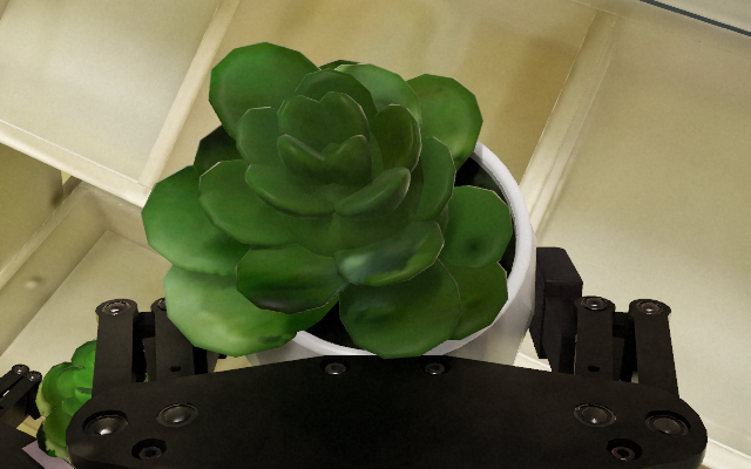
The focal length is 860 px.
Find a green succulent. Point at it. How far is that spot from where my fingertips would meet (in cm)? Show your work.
Where the fingertips would meet: at (382, 287), depth ≈ 18.8 cm
Green succulent: at (351, 237), depth ≈ 13.8 cm
Forward = object depth − fingertip depth = 13.8 − 18.8 = -5.0 cm
Right of the fingertips ≈ -0.5 cm
Down from the fingertips ≈ -1.1 cm
Straight-line distance = √(forward² + right² + down²) = √((-5.0)² + (-0.5)² + (-1.1)²) = 5.1 cm
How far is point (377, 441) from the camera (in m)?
0.12
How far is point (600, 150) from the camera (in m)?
0.32
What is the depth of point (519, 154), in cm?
33.1
